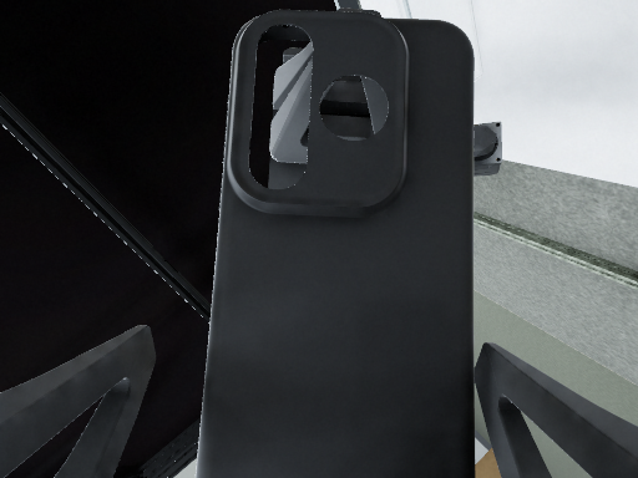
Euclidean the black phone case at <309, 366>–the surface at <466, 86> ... 10 centimeters.
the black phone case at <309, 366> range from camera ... 10 centimeters.
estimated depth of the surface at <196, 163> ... 114 centimeters.
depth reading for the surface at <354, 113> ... 19 centimeters.
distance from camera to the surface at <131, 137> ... 103 centimeters.
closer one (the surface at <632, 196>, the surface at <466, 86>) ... The surface at <466, 86>.
